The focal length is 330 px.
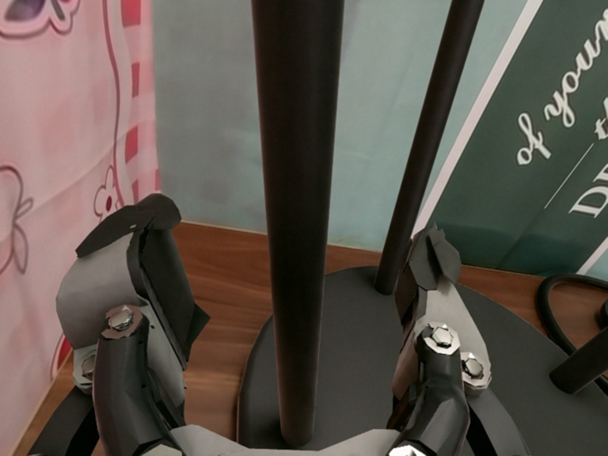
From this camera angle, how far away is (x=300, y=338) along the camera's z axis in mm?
143

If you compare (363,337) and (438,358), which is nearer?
(438,358)

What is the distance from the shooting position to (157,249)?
0.093 metres

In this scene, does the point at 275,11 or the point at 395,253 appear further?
the point at 395,253

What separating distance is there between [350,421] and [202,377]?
12.2 centimetres

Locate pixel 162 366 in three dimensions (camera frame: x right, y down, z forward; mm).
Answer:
(-37, 36, 87)

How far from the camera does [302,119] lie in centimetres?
8.5

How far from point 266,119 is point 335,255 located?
14.42 inches

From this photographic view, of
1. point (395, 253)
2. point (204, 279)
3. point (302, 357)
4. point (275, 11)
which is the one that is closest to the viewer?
point (275, 11)

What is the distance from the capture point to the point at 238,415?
0.231 meters

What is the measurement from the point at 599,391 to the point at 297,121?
373mm

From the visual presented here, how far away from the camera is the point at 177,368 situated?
0.103m

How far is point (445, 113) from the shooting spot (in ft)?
0.867

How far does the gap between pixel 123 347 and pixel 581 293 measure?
0.653m

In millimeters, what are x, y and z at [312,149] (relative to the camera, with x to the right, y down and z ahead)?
(2, -21, 90)

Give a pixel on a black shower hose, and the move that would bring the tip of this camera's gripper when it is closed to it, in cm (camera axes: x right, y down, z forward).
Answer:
(568, 347), offset (31.1, 13.7, 25.6)

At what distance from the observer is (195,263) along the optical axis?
0.372 metres

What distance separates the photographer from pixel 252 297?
35.2cm
